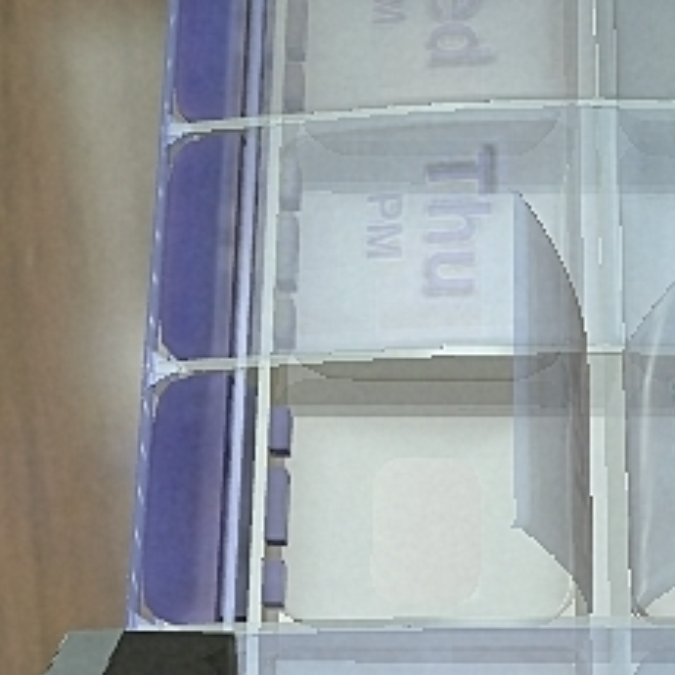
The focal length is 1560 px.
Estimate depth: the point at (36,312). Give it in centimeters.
Approximately 21.5 cm.
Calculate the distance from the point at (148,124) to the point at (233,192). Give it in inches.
1.2 in or so.
